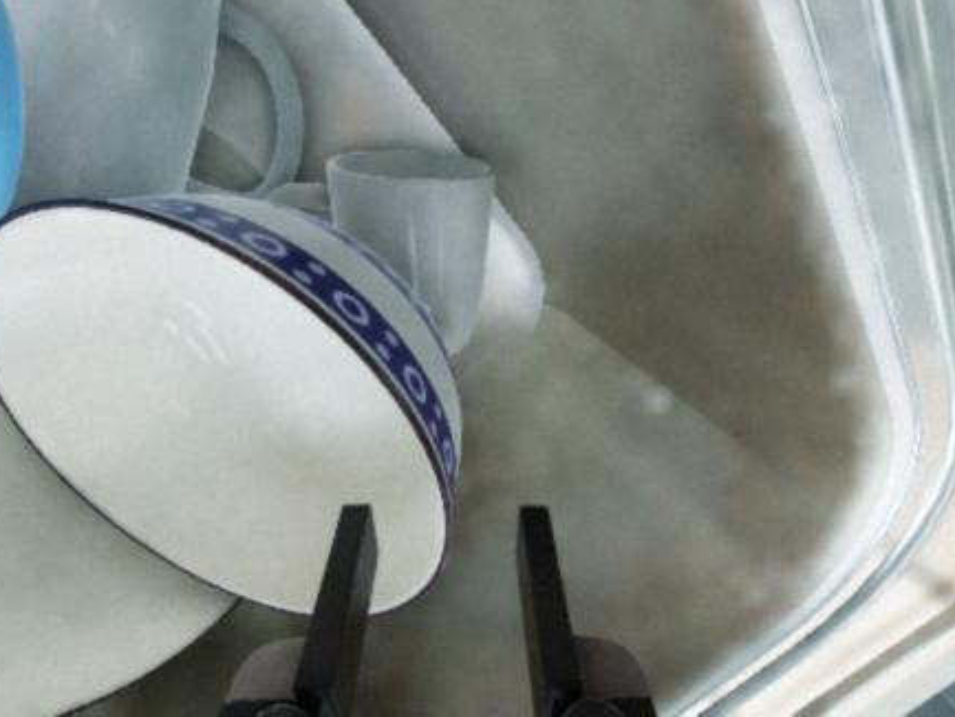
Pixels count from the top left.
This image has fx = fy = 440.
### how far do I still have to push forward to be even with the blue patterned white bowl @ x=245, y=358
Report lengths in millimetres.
I'd say 88 mm.

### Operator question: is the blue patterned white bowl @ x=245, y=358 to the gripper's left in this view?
Yep

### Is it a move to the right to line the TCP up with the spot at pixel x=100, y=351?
Nope

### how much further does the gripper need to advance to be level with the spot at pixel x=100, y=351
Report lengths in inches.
That'd be 2.5 in.

